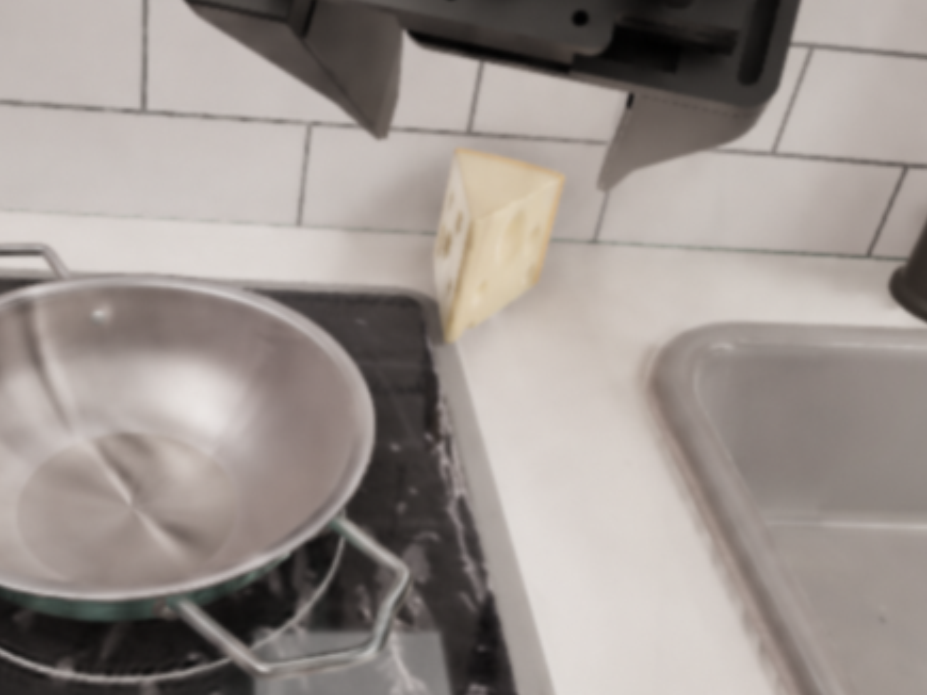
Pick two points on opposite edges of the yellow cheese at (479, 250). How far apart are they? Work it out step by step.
Actual size: about 3.3 cm
Edge pixels: (437, 240), (541, 266)
Size in the image = sqrt((541 - 437)^2 + (266 - 240)^2) = 107 px
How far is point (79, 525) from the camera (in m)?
0.235
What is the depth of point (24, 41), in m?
0.316
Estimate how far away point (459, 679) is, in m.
0.216
